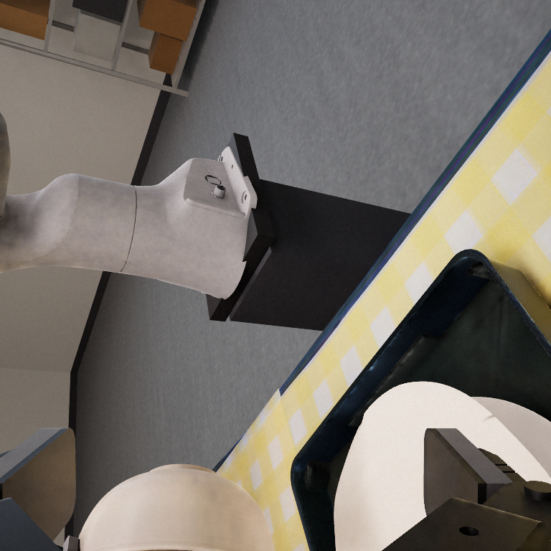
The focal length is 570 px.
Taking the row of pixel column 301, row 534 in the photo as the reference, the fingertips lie above it.
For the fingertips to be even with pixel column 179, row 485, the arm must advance 15.2 centimetres.
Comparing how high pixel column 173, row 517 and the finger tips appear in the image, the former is lower.
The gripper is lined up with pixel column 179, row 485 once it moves 4.4 centimetres left and 6.8 centimetres down.
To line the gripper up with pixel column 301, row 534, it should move 3.1 centimetres right and 21.2 centimetres down.
